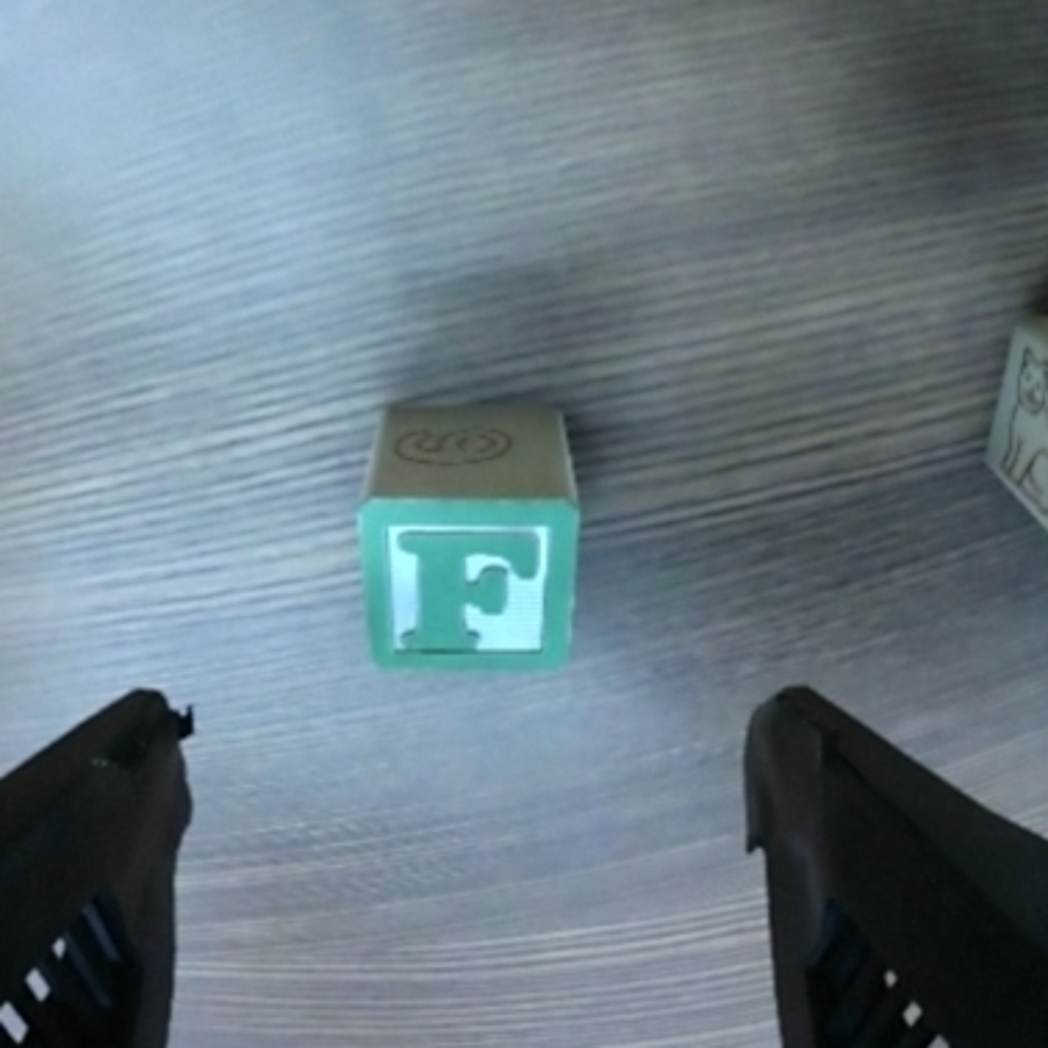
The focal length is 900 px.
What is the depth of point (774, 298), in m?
0.137
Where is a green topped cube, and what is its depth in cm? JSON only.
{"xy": [503, 505], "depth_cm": 11.9}
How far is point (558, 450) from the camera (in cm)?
13.1
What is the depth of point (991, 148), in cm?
12.5
